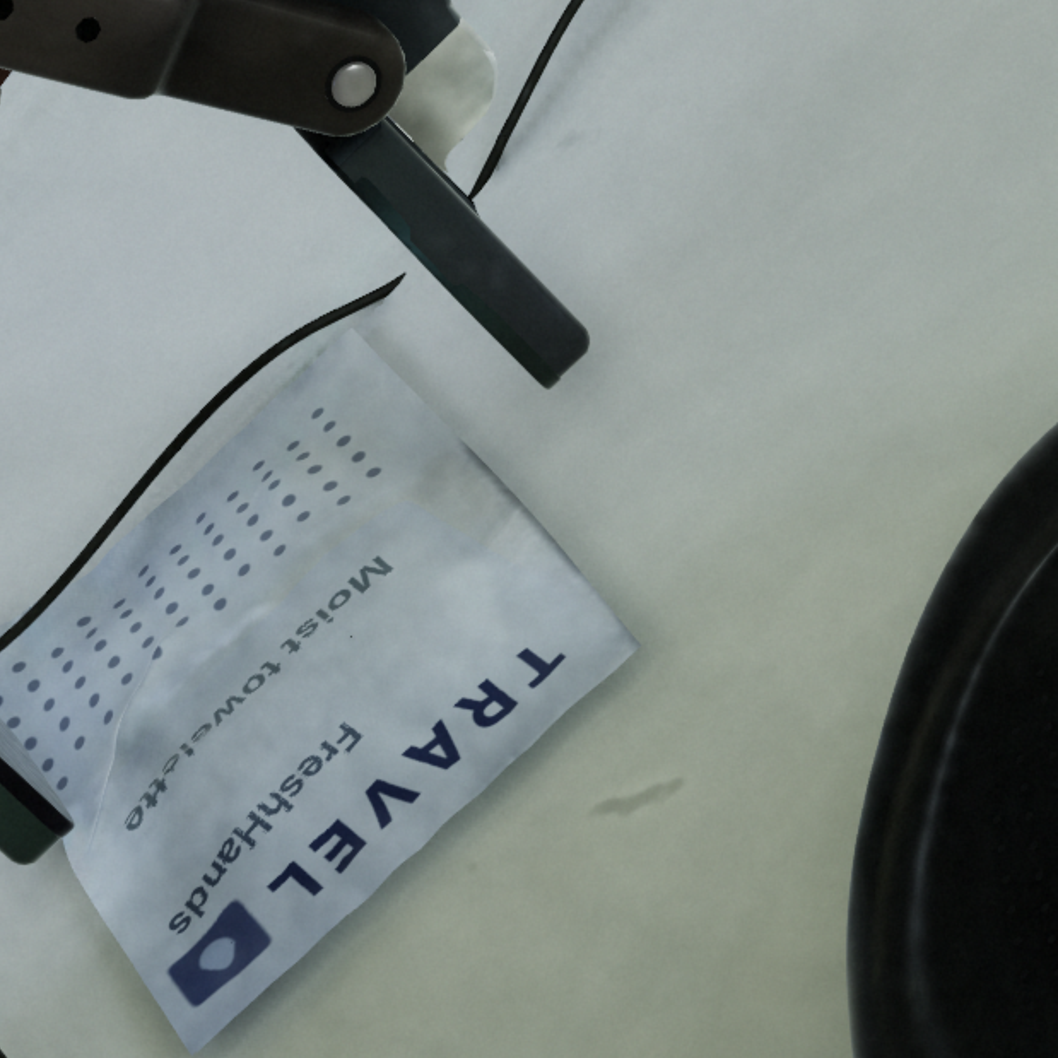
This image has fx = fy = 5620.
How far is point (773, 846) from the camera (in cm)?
52.0
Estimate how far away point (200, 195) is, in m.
0.65
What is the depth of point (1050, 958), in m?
0.41
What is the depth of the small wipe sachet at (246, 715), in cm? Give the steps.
Actual size: about 6.0 cm
Edges: (75, 872), (502, 482)
Apparent size = sqrt((502 - 75)^2 + (872 - 482)^2) = 578 px
Distance from the camera = focal length * actual size / apparent size = 5620 * 6.0 / 578 = 58.3 cm
